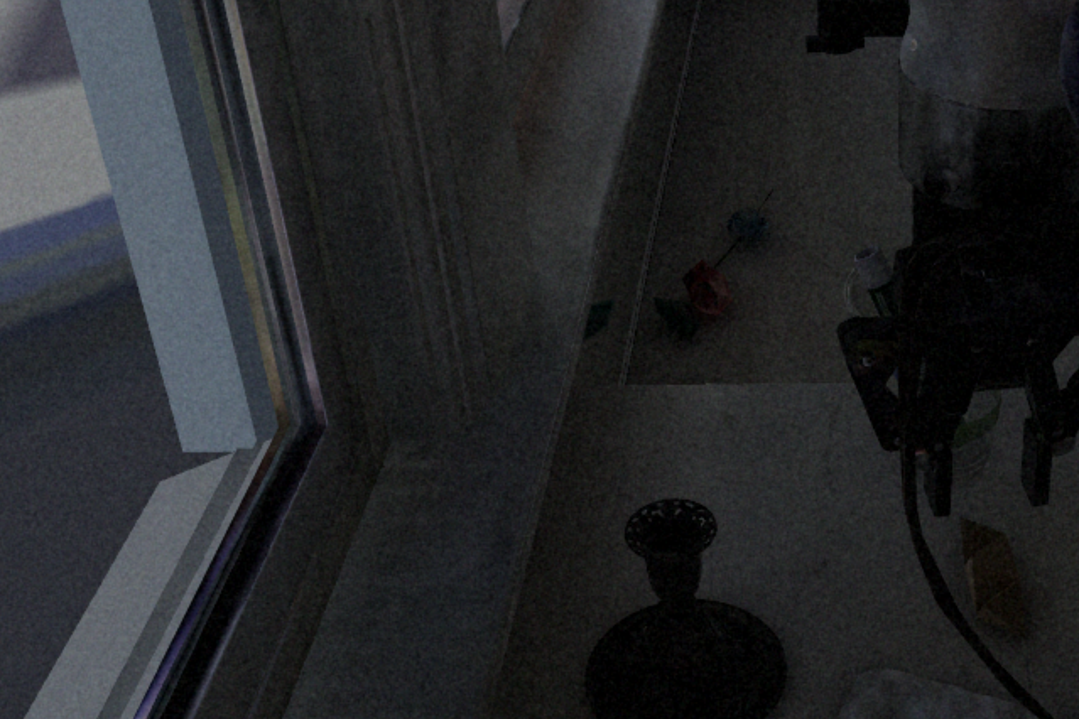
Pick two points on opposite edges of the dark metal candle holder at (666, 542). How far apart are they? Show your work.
True size ≈ 8.1 cm
Edge pixels: (631, 613), (786, 656)
Size in the image = √((786 − 631)² + (656 − 613)²) = 161 px
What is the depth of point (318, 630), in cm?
73.0
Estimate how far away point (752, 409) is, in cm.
96.4
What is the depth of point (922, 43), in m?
0.657
